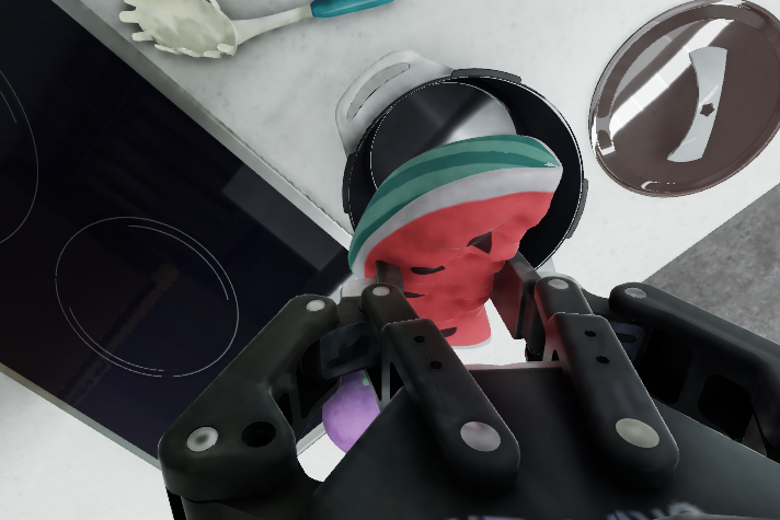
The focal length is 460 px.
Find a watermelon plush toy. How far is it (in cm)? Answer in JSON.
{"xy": [490, 208], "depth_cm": 11.9}
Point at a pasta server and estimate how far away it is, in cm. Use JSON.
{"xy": [183, 21], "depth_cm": 26.8}
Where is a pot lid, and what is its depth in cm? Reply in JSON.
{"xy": [701, 93], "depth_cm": 25.1}
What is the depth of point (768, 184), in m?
0.289
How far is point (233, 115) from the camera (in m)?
0.292
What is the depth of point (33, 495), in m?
0.460
